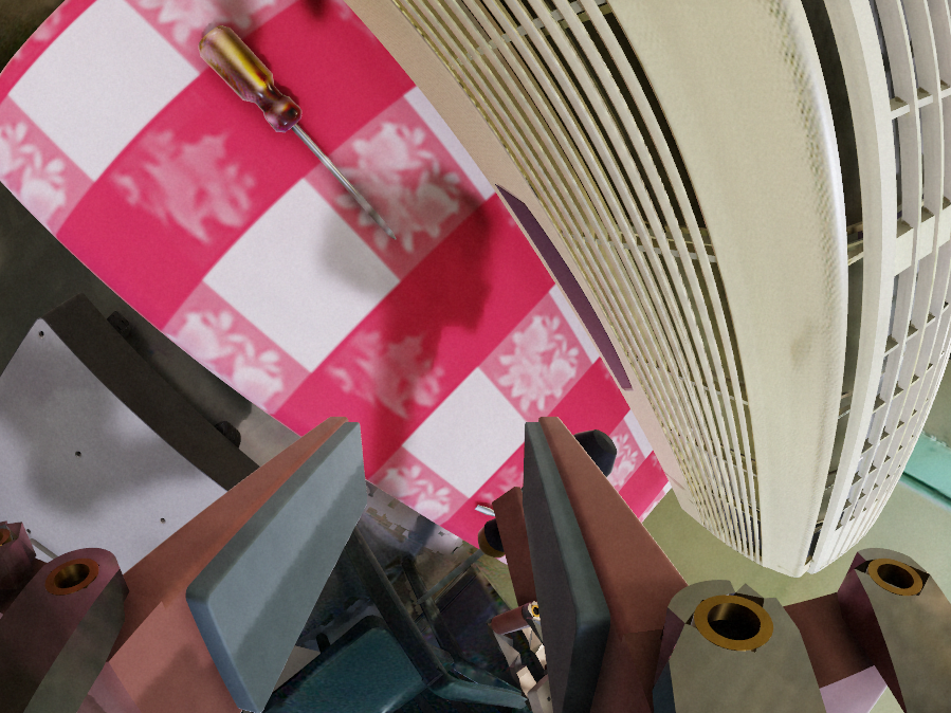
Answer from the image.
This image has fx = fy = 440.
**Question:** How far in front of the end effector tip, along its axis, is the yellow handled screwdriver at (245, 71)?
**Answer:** around 121 mm

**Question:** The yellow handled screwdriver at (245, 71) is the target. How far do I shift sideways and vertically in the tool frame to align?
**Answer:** 122 mm left; 170 mm up

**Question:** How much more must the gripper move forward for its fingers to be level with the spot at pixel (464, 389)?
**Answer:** around 262 mm

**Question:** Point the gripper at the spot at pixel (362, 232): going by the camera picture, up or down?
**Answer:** up

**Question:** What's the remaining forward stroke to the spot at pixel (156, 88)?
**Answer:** around 110 mm

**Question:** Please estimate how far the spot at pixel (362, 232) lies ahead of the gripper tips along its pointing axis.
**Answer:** around 197 mm

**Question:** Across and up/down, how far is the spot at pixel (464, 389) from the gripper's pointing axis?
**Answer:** 9 mm left; 43 mm down

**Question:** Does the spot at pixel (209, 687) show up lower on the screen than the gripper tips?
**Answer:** yes

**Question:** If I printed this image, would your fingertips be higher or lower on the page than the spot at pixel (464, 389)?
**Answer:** lower

